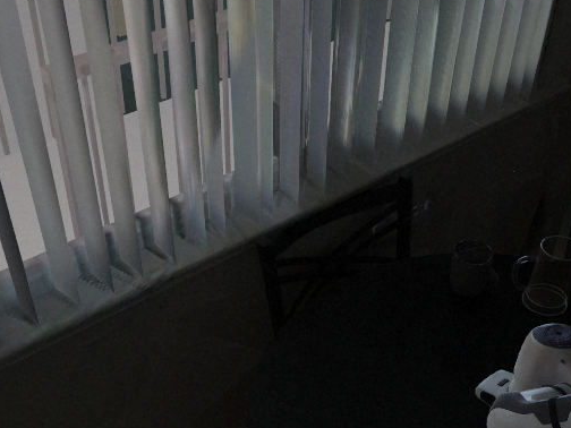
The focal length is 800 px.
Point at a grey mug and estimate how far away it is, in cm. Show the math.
Position in the image: (463, 258)
Edges: (474, 240), (474, 295)
Size in pixels = 295 − 240 = 55 px
Actual size ≈ 12.4 cm
Depth = focal length × actual size ÷ size in pixels = 800 × 12.4 ÷ 55 = 180.4 cm
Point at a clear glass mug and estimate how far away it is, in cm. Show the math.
Position in the image: (559, 282)
Edges: (532, 311), (555, 235)
Size in pixels = √((555 − 532)² + (311 − 235)²) = 79 px
Actual size ≈ 17.3 cm
Depth = focal length × actual size ÷ size in pixels = 800 × 17.3 ÷ 79 = 175.2 cm
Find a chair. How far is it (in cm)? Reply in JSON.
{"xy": [278, 244], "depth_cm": 178.8}
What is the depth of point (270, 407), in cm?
158.2
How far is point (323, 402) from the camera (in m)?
1.59
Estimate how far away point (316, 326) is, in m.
1.75
